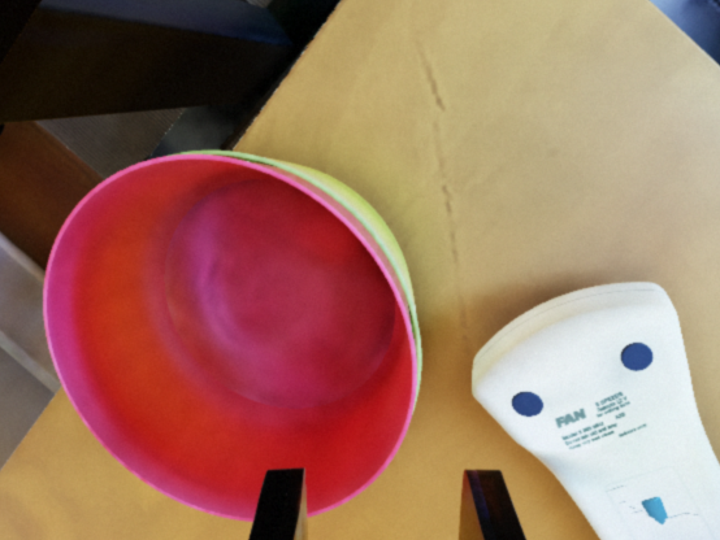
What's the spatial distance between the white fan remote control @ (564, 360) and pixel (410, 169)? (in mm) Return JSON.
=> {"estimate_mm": 81}
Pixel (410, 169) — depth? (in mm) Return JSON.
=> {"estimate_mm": 218}
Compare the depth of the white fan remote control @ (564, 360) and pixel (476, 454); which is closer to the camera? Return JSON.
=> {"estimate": "white fan remote control @ (564, 360)"}
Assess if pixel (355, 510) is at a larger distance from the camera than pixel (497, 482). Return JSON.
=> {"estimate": true}
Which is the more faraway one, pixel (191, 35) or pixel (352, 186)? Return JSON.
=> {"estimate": "pixel (191, 35)"}
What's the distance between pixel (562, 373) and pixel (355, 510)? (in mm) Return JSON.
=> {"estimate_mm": 122}
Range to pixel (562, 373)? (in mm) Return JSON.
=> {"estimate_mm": 183}
